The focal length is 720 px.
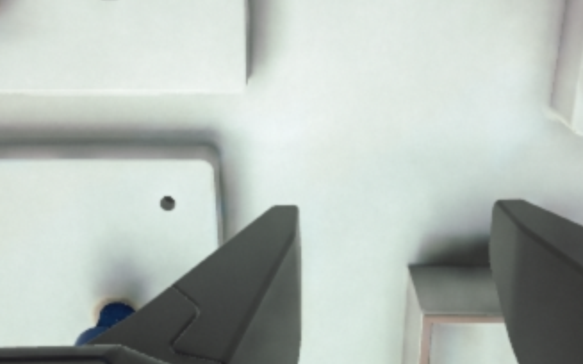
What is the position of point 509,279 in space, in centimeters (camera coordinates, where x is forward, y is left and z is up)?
(10.0, -3.0, -1.4)

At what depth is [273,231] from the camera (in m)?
0.096

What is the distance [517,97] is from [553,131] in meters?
0.012

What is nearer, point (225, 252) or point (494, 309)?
point (225, 252)

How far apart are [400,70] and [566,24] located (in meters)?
0.034

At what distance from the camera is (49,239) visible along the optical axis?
159 mm

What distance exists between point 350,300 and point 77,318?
0.211ft

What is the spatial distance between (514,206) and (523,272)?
12 mm

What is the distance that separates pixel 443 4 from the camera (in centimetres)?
14.6

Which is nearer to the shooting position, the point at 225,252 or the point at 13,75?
the point at 225,252

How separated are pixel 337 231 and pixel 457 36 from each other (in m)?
0.051

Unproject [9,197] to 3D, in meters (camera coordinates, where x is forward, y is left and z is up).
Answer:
(0.155, 0.060, -0.003)

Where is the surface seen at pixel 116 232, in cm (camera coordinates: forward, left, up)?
(15.8, 3.8, -1.1)

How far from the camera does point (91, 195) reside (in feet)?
0.506

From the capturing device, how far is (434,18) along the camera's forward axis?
0.482 ft

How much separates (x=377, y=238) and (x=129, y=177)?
5.8cm

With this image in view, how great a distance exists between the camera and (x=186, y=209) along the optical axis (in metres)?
0.155

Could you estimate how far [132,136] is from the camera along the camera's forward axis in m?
0.158

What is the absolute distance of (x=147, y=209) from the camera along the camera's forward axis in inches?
6.11

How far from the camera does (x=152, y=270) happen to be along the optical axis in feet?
0.529
